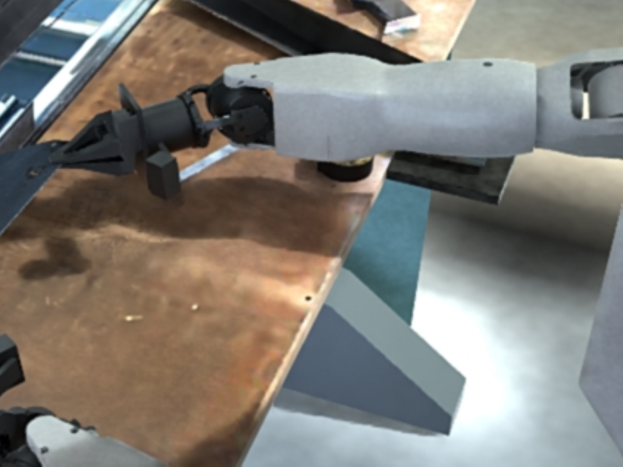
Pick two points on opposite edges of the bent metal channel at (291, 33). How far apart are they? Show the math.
True span ≈ 6.8 cm
Edges: (283, 52), (305, 5)
Apparent span = √((305 - 283)² + (52 - 5)²) = 52 px
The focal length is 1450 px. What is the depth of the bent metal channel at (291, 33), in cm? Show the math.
Distance from the camera = focal length × true span / apparent span = 1450 × 6.8 / 52 = 189.6 cm
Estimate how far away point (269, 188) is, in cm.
165.5
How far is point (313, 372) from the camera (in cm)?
266.0
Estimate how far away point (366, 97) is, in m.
1.52
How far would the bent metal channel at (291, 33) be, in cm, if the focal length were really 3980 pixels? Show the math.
Distance from the camera = focal length × true span / apparent span = 3980 × 6.8 / 52 = 520.5 cm
